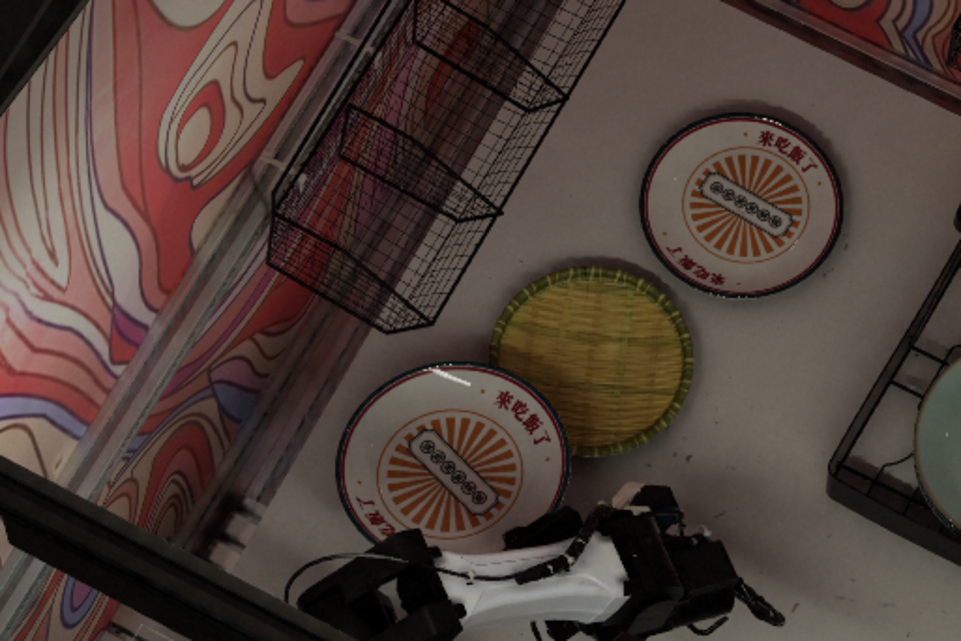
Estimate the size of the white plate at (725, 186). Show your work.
Physical span ≈ 18.0 cm
Edges: (638, 206), (844, 206)
Apparent span = 844 − 638 = 206 px
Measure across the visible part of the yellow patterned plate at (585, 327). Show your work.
Physical span ≈ 17.8 cm
Edges: (533, 281), (666, 426)
Apparent span = √((666 − 533)² + (426 − 281)²) = 197 px
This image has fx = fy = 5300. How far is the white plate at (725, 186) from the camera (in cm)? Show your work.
Distance from the camera = focal length × physical span ÷ apparent span = 5300 × 18.0 ÷ 206 = 463.1 cm
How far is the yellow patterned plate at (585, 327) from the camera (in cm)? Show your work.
Distance from the camera = focal length × physical span ÷ apparent span = 5300 × 17.8 ÷ 197 = 478.9 cm
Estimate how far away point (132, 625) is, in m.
4.543
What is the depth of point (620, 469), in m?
4.582
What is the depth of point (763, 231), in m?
4.652
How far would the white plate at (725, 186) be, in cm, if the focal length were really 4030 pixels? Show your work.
Distance from the camera = focal length × physical span ÷ apparent span = 4030 × 18.0 ÷ 206 = 352.1 cm
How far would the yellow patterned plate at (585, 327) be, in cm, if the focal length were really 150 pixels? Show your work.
Distance from the camera = focal length × physical span ÷ apparent span = 150 × 17.8 ÷ 197 = 13.6 cm
